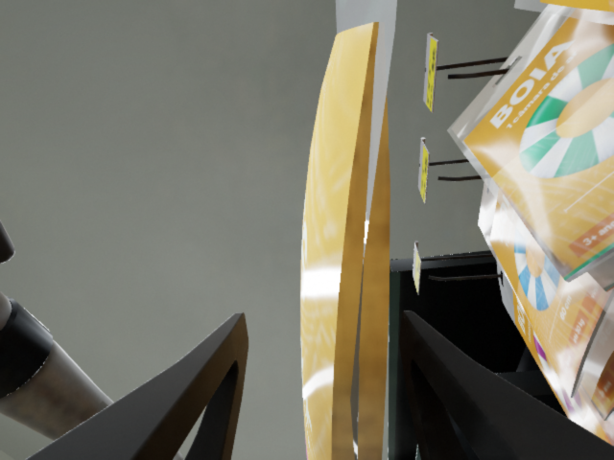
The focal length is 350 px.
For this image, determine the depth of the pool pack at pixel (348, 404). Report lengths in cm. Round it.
Approximately 8 cm.

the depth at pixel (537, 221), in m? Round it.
Approximately 0.25 m.

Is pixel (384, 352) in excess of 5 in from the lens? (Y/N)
N.

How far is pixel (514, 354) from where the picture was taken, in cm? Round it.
Approximately 115 cm.

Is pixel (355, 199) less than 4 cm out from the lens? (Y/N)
N.

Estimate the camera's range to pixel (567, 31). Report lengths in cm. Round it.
Approximately 32 cm.

